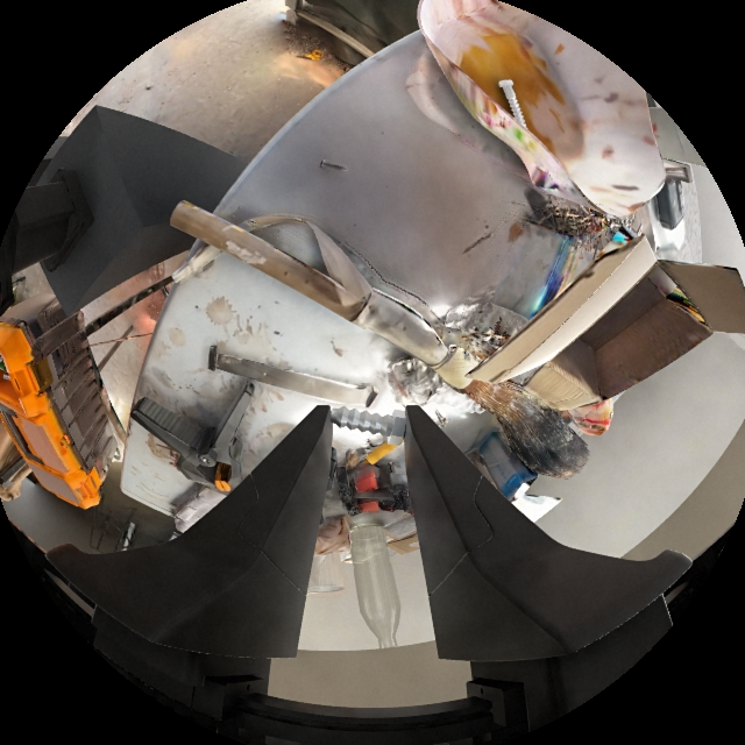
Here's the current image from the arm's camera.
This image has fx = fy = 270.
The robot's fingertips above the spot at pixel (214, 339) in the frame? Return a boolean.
False.
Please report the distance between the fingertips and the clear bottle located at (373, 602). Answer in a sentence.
Distance from the claw tips to the clear bottle is estimated at 0.393 m.
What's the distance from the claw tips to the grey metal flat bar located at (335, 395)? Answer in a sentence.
The distance from the fingertips to the grey metal flat bar is 0.153 m.
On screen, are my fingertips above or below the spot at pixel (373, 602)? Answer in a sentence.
In the picture, the fingertips are above the spot at pixel (373, 602).
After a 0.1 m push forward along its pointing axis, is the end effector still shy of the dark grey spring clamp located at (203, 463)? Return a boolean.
False
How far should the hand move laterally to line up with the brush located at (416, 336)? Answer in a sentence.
Lining my fingers up with the brush takes a sideways move of 0.033 m to the right.
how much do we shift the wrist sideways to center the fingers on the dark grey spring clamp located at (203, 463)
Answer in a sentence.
The side offset from the fingertips to the dark grey spring clamp located at (203, 463) works out to 0.160 m to the left.
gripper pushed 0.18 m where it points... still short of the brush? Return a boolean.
False
